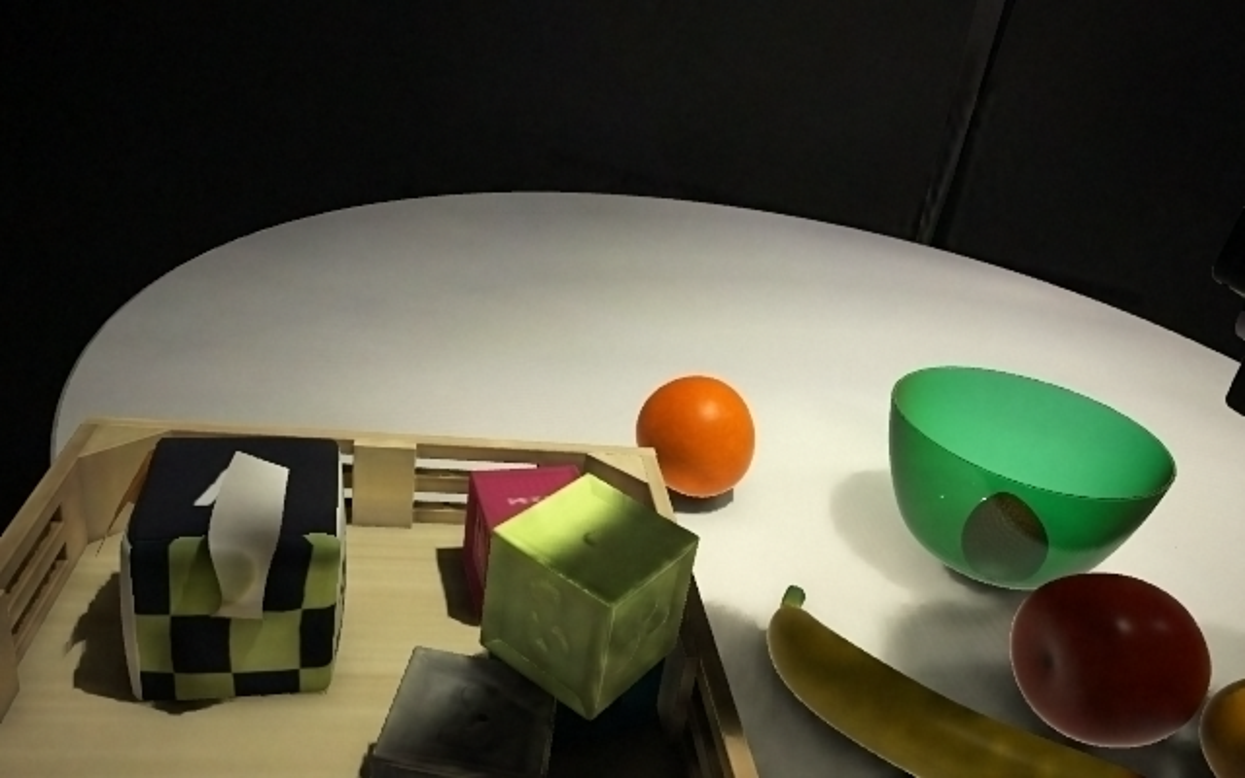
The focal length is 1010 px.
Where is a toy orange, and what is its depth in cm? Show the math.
Position in the image: (693, 463)
Opposite edges: (663, 385), (735, 485)
Apparent size = √((735 - 663)² + (485 - 385)²) = 123 px
Physical size ≈ 7.1 cm
Depth = focal length · physical size / apparent size = 1010 · 7.1 / 123 = 58.3 cm
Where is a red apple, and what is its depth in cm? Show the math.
Position in the image: (1140, 691)
Opposite edges: (1110, 574), (1110, 746)
Apparent size = 746 - 574 = 172 px
Physical size ≈ 7.3 cm
Depth = focal length · physical size / apparent size = 1010 · 7.3 / 172 = 42.9 cm
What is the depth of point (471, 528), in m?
0.492
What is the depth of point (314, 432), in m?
0.501
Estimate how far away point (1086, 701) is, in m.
0.424
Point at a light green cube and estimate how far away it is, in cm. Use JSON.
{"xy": [594, 594], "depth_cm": 32.6}
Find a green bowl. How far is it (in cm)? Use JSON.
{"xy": [971, 432], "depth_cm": 63.5}
